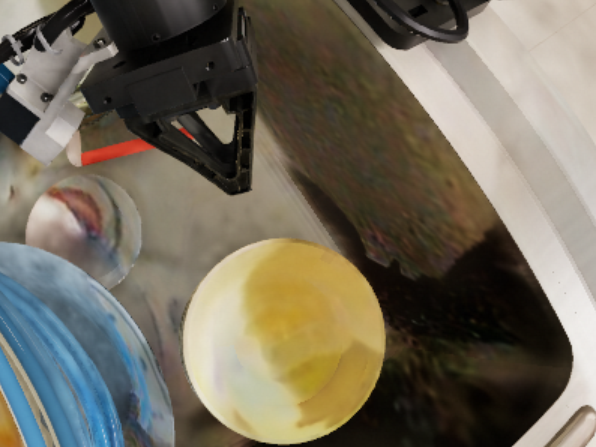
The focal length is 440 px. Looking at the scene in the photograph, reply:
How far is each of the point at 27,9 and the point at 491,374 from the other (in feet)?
1.467

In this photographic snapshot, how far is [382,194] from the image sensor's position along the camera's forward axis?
24.7 cm

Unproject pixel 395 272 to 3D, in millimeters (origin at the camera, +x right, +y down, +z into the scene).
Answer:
(66, 33, 290)

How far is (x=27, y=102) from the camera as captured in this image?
0.583 ft

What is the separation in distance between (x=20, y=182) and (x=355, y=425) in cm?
33.2

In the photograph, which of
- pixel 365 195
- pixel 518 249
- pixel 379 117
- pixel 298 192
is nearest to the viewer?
pixel 518 249

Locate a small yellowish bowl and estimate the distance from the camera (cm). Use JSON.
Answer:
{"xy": [245, 326], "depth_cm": 26.9}

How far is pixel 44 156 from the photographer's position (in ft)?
0.676

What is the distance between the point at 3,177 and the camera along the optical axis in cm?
32.7

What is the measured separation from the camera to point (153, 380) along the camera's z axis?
0.254m

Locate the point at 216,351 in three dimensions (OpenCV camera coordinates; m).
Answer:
(-0.046, 0.077, 0.250)

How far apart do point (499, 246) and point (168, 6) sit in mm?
169

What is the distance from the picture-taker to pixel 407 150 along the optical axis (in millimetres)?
201

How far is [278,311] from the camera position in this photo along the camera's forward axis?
0.277 meters

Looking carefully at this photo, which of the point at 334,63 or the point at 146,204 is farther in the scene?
the point at 146,204

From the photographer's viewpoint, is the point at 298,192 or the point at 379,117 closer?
the point at 379,117

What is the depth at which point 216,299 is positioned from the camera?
246 millimetres

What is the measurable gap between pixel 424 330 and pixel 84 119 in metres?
0.306
